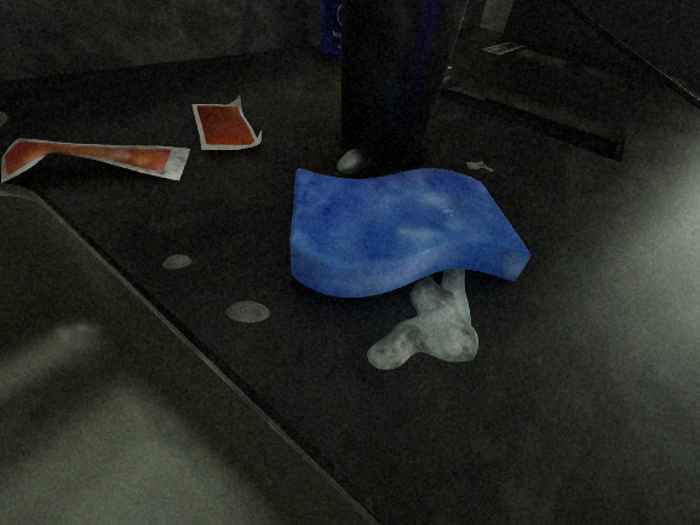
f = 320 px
<question>If you stretched a string from the blue sponge seen at column 435, row 225 straight to the sauce sachet seen at column 214, row 121, how long would it be?</question>
<answer>They're about 18.4 centimeters apart.</answer>
<question>I'd like the distance from the camera to the blue sponge seen at column 435, row 225.</question>
<answer>About 14.9 centimeters from the camera.</answer>
<question>For this photo, is the spot at column 648, row 434 or the sauce sachet seen at column 214, row 121 closer to the camera?</question>
<answer>The spot at column 648, row 434, by the look of it.</answer>
<question>If I'm looking through this camera, how far away is the spot at column 78, row 391?</question>
<answer>Close to 25.2 centimeters.</answer>
<question>What's the 3D distance the spot at column 81, row 119 to the spot at column 362, row 132?</question>
<answer>Looks like 19.3 centimeters.</answer>
<question>Distance from camera to the spot at column 431, row 266 minus distance to the spot at column 382, row 378: what is it?</question>
<answer>About 3.0 centimeters.</answer>
<question>What's the distance between the spot at column 382, row 378 and the spot at column 658, row 145?</question>
<answer>The distance is about 42.5 centimeters.</answer>
<question>Range to the spot at column 658, row 145?</question>
<answer>31.1 centimeters, roughly.</answer>
